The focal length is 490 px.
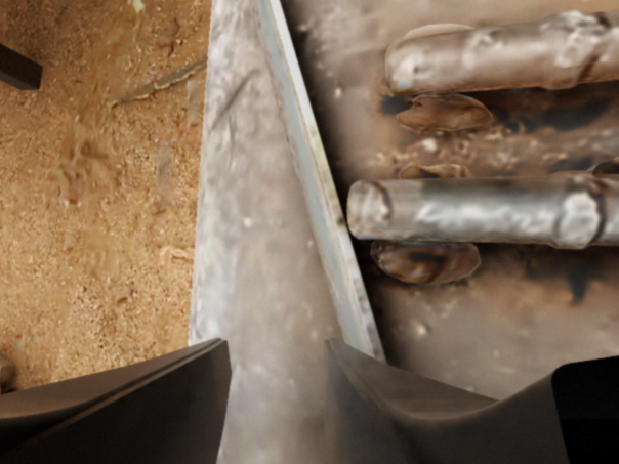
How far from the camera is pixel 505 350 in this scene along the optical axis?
11.6 cm

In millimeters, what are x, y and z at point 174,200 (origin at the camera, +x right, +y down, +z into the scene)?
(-184, -43, 674)

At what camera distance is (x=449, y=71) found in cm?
11.0

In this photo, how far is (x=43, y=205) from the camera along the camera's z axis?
29.46 inches

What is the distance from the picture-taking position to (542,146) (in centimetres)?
11.8

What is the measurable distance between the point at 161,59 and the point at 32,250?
0.345 m

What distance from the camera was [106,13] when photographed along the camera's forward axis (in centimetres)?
75.9

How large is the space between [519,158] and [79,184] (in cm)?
72.7

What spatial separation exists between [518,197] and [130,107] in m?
0.715

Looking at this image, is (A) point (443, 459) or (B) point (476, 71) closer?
(A) point (443, 459)

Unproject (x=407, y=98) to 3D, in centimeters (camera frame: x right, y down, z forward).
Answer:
(2.6, -3.5, 13.1)

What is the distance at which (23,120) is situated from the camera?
30.88 inches

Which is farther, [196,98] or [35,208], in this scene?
[35,208]

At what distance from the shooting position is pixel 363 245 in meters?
0.129

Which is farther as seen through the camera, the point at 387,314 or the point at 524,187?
the point at 387,314

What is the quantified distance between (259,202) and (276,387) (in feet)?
0.166

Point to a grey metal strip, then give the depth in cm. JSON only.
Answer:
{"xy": [295, 103], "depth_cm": 12.1}

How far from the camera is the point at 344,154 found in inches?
5.24
